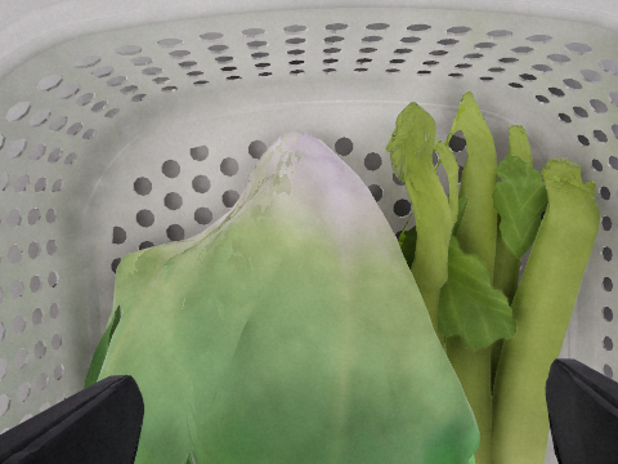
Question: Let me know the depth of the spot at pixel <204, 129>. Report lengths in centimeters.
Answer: Roughly 26.8 centimeters.

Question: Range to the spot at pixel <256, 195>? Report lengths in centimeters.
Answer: Roughly 23.8 centimeters.

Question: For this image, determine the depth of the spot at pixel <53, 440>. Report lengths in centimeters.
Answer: Roughly 11.0 centimeters.

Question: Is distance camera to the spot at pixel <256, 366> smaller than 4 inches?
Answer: No.

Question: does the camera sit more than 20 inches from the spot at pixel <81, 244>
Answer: No.

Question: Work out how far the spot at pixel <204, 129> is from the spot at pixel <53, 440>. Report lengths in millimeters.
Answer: Roughly 172 millimeters.

